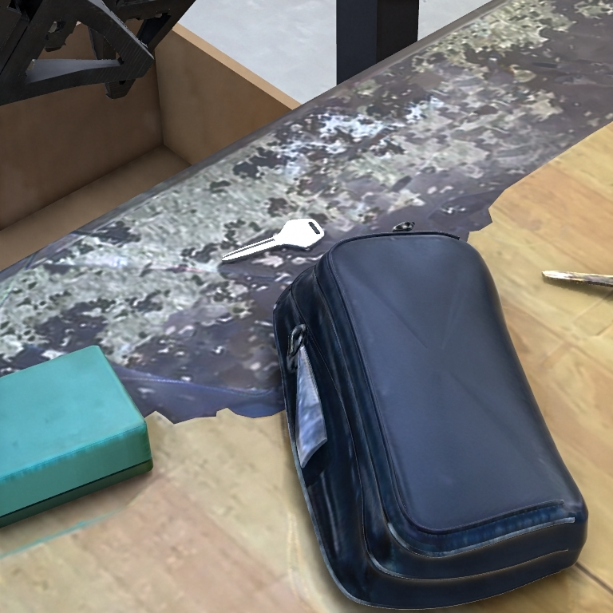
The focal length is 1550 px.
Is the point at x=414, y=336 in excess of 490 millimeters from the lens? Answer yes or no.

yes

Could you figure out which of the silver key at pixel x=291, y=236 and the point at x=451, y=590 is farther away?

the silver key at pixel x=291, y=236

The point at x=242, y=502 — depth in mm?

752 millimeters

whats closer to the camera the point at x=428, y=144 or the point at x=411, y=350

the point at x=411, y=350

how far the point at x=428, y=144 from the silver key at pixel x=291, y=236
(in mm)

121 millimeters

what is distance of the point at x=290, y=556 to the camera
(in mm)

728 millimeters

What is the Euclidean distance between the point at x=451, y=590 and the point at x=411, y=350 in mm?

119 millimeters

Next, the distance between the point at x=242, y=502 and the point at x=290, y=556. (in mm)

40 millimeters

